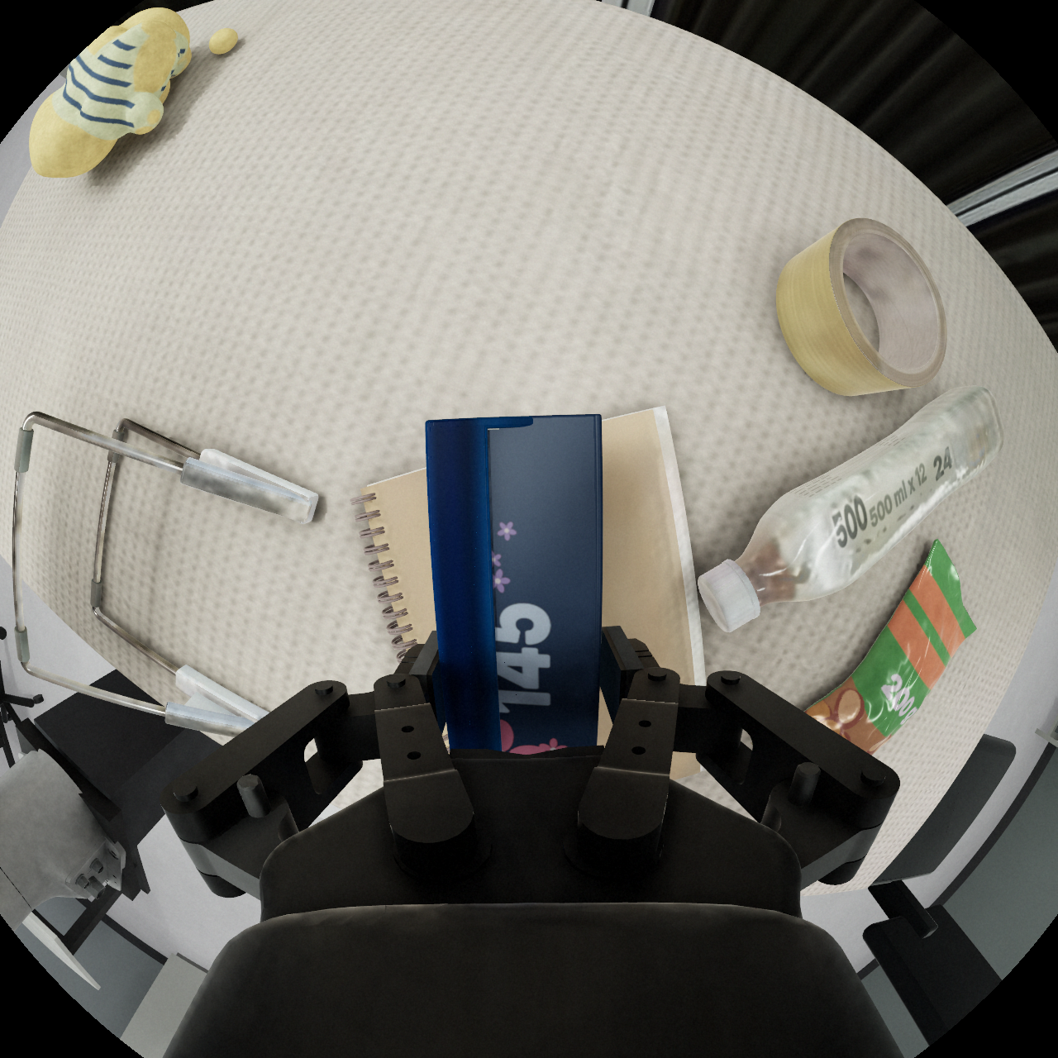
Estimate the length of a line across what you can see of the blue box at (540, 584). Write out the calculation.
True size: about 4.6 cm
Endpoints: (433, 588), (602, 582)
Apparent size = sqrt((602 - 433)^2 + (588 - 582)^2) = 169 px
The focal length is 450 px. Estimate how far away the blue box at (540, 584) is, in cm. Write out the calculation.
Depth = focal length * true size / apparent size = 450 * 4.6 / 169 = 12.2 cm
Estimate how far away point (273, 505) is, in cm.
19.1
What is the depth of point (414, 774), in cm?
6.5
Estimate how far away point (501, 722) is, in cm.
13.0
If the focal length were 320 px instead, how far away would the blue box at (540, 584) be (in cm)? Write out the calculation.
Depth = focal length * true size / apparent size = 320 * 4.6 / 169 = 8.7 cm
